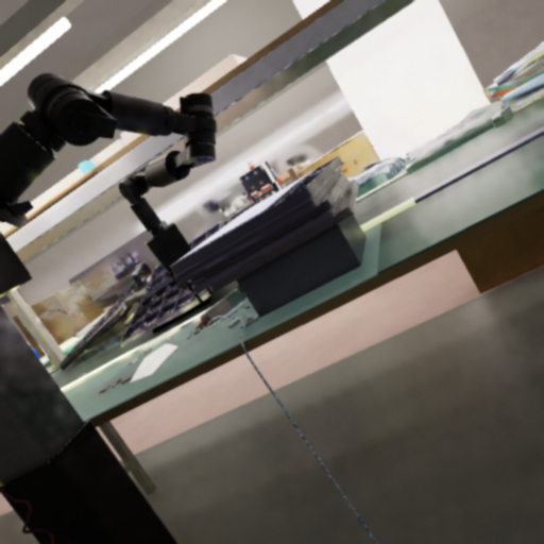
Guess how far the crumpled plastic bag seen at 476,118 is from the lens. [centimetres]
~195 centimeters.

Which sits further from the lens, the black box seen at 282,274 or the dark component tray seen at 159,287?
The dark component tray.

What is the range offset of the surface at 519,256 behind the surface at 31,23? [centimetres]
~120 centimeters.

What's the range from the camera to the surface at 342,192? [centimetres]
~133 centimeters.

